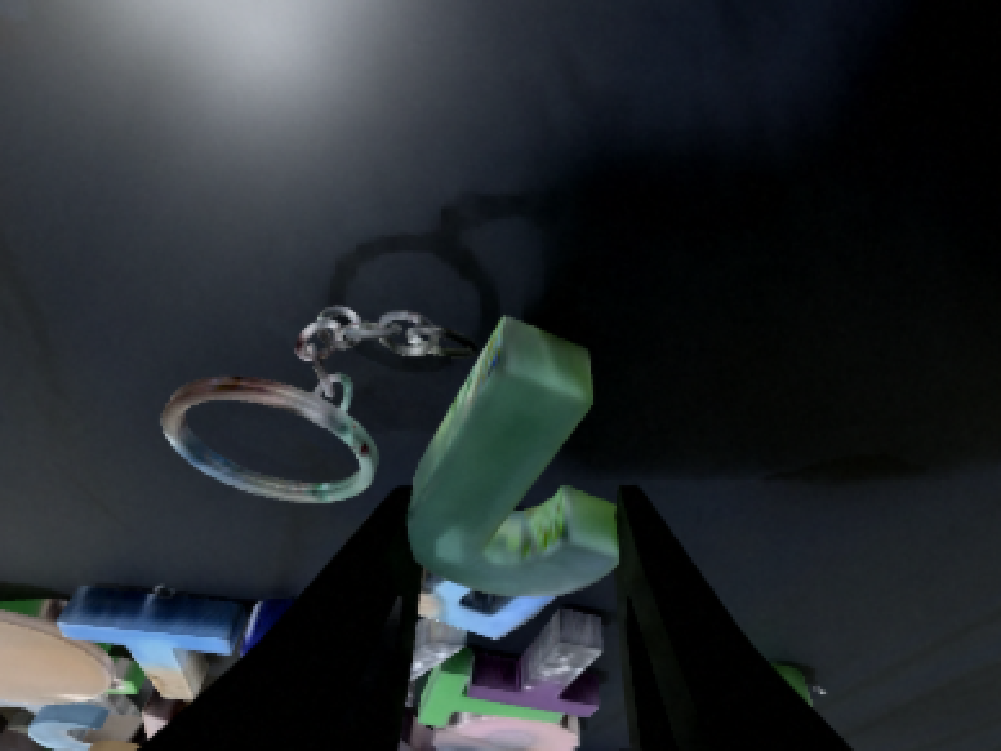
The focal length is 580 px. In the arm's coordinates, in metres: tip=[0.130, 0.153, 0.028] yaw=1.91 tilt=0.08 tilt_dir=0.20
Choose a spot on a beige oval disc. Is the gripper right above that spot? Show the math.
Beige oval disc: pixel (27, 654)
Where the gripper would land: (524, 394)
Error right in the image ≈ -0.139 m
Error up in the image ≈ -0.092 m
Image right, in the arm's axes = (cos(yaw), sin(yaw)) = (cos(1.91), sin(1.91)) = (-0.333, 0.943)
Image up, in the arm's axes = (-sin(yaw), cos(yaw)) = (-0.943, -0.333)
Move = error right × image right + error up × image up = -0.139 × (-0.333, 0.943) + (-0.092) × (-0.943, -0.333) = (0.133, -0.100) m
Goal = tip + move = (0.130, 0.153) + (0.133, -0.100) = (0.263, 0.053) m
Length of the move = √(0.133² + (-0.100)²) = 0.166 m
Lined up (within 0.02 m)? 0.166 ≥ 0.02, so no
